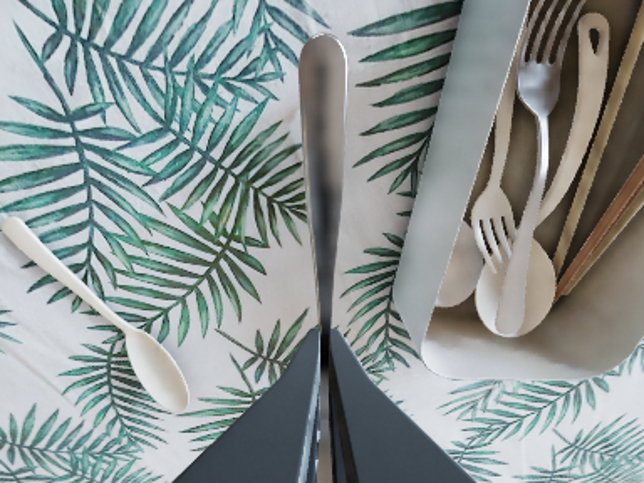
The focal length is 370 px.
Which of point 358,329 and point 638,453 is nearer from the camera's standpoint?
point 358,329

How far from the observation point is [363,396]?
7.0 centimetres

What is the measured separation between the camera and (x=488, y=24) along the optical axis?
155 millimetres

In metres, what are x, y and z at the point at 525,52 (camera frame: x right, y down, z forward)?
(0.103, -0.096, 0.194)

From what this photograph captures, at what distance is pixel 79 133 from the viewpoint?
18.3cm

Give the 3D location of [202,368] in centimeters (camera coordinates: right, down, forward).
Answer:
(-8.8, 9.2, 26.3)

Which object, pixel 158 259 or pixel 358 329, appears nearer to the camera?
pixel 158 259

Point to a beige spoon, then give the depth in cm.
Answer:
(591, 94), 18.7 cm

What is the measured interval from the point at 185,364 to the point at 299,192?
152 mm

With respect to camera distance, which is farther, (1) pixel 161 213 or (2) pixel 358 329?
(2) pixel 358 329

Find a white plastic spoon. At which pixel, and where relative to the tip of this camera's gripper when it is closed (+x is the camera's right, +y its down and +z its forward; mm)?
[156, 366], offset (-115, 55, 135)

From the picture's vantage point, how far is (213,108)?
187mm

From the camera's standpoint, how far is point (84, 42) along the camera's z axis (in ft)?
0.547

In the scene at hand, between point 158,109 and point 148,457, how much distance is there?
27.8 centimetres

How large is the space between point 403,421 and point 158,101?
18.4cm

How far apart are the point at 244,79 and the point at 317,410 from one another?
0.157m

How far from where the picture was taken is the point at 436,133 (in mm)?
196

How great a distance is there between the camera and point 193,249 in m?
0.221

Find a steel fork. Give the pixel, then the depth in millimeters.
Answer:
[542, 86], 194 millimeters

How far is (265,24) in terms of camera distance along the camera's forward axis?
0.174 meters

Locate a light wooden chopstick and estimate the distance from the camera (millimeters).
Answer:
[579, 198], 229 millimeters
